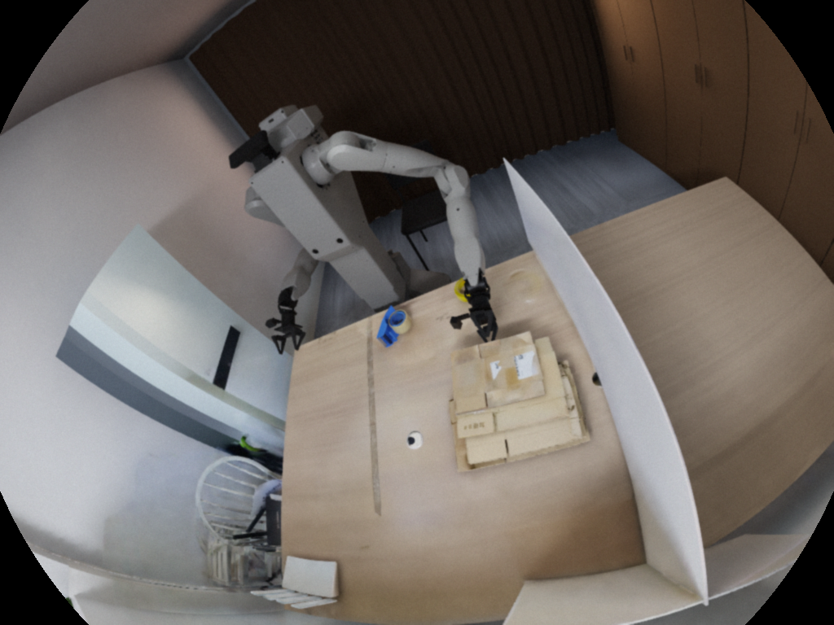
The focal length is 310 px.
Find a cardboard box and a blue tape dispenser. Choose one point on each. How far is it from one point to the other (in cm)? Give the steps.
Cardboard box: pixel (485, 370), depth ≈ 87.4 cm
Blue tape dispenser: pixel (387, 332), depth ≈ 123.1 cm
Offset in the image plane ≈ 32.8 cm
Depth offset = 123.1 − 87.4 = 35.7 cm
Total distance = √(offset in the image plane² + depth offset²) = √(32.8² + 35.7²) = 48.5 cm
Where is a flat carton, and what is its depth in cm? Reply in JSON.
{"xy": [565, 429], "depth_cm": 68.9}
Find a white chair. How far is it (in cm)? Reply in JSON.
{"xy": [263, 538], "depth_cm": 108.0}
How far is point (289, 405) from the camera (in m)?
1.259
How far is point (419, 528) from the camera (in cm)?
75.5
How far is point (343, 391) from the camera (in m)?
1.179
